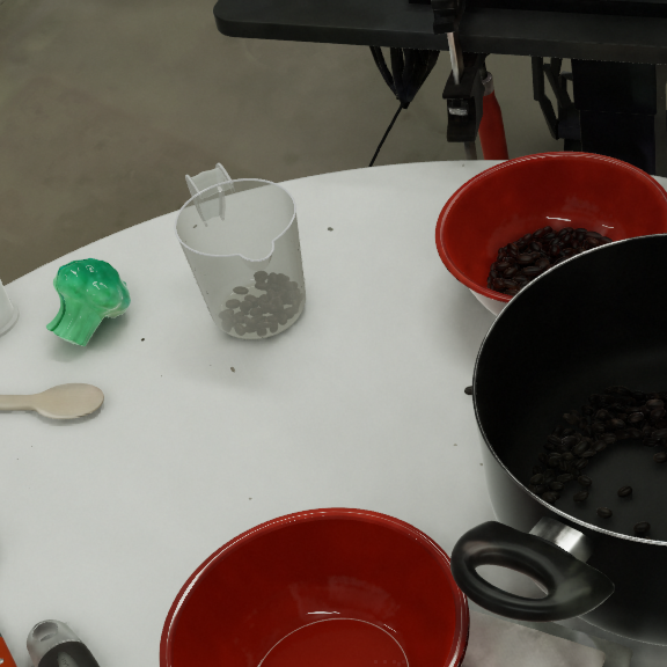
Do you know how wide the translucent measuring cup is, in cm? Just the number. 7.5
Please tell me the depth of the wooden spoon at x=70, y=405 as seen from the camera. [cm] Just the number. 105.0
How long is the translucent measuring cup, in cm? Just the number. 11.1
